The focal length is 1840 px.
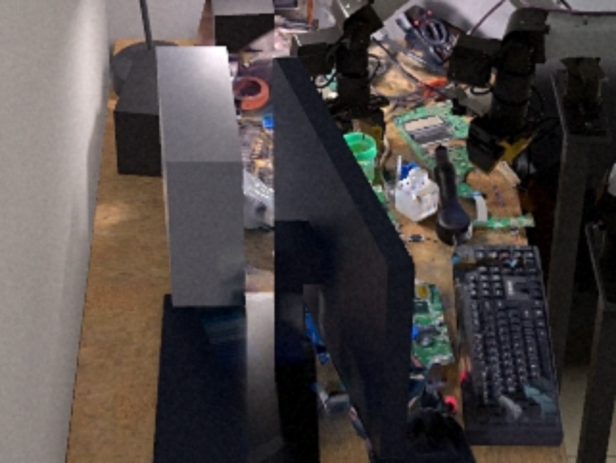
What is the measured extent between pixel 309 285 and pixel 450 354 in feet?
0.783

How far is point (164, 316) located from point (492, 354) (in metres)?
0.498

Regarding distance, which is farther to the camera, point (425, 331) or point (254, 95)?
point (254, 95)

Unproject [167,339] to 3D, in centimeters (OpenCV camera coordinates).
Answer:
(-20.7, 15.9, 273.0)

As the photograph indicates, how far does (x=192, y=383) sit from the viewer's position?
265.2 centimetres

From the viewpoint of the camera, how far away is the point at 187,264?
274.5 cm

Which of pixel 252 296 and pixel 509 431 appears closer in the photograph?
pixel 509 431

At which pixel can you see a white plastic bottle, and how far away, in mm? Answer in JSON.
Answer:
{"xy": [409, 191], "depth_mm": 2958}

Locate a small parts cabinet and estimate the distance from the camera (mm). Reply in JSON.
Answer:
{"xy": [206, 225], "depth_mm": 2705}

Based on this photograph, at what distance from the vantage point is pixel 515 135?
2.776 meters

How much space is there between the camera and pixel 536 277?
2819mm

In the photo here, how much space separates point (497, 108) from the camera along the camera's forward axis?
275.4 centimetres

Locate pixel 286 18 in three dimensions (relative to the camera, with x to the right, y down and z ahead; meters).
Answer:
(-0.037, -0.372, 3.218)

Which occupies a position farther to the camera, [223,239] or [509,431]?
[223,239]

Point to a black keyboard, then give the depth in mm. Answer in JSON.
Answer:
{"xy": [515, 373], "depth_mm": 2633}

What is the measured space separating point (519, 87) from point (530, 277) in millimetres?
304

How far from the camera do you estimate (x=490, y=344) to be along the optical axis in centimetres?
268.4

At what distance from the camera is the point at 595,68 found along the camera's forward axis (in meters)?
3.162

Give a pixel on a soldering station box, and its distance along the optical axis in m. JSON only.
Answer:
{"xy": [238, 27], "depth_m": 3.086}

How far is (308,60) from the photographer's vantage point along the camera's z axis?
301.1 centimetres

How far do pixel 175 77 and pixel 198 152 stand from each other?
8.46 inches
